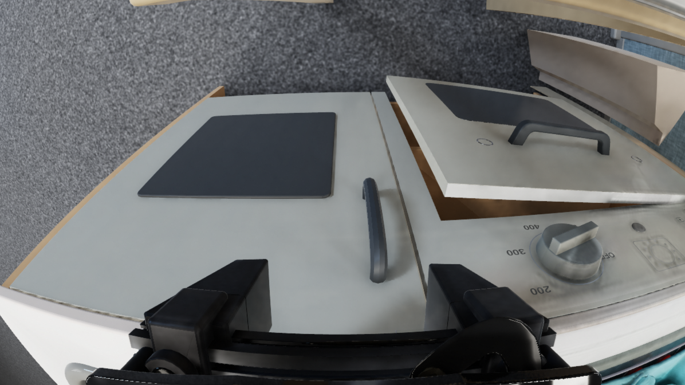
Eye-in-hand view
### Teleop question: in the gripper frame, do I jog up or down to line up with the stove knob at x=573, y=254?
Down

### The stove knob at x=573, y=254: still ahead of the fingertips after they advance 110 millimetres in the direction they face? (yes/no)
No

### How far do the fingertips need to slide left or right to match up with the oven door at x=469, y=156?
9.5 centimetres to the right

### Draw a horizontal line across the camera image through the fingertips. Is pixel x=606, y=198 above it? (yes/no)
Yes

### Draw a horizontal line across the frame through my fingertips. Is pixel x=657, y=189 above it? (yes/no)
Yes

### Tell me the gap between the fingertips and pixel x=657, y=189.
~30.0 centimetres

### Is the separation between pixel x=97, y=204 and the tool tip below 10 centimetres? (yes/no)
No

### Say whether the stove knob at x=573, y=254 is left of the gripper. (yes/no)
No

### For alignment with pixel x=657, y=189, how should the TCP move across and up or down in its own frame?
27.8 centimetres to the right and 1.6 centimetres up

